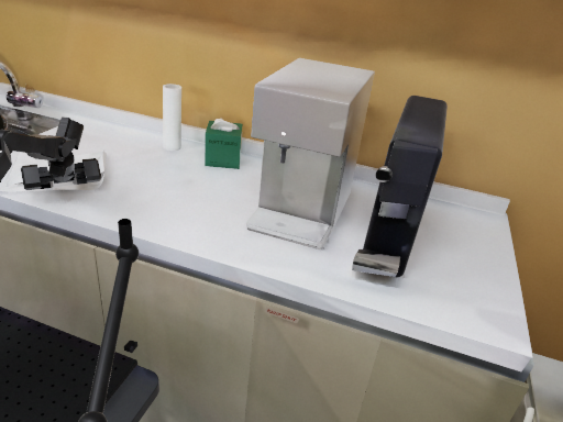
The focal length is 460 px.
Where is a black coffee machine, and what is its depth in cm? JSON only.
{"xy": [418, 120], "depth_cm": 105.1}
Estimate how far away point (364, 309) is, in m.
0.992
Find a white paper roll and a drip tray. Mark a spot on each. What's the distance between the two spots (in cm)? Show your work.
White paper roll: at (173, 128), depth ≈ 152.4 cm
Drip tray: at (282, 219), depth ≈ 121.2 cm
Offset in the image plane ≈ 47.1 cm
Depth offset = 152.4 − 121.2 = 31.2 cm
Straight-line distance = √(offset in the image plane² + depth offset²) = √(47.1² + 31.2²) = 56.5 cm
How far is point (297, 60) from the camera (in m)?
1.232
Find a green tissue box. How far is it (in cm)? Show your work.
Location: (227, 154)
Edges: (221, 168), (224, 121)
Apparent size = √((224 − 221)² + (168 − 121)²) = 47 px
Actual size ≈ 15.1 cm
Depth = focal length × actual size ÷ apparent size = 460 × 15.1 ÷ 47 = 147.8 cm
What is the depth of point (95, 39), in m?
1.618
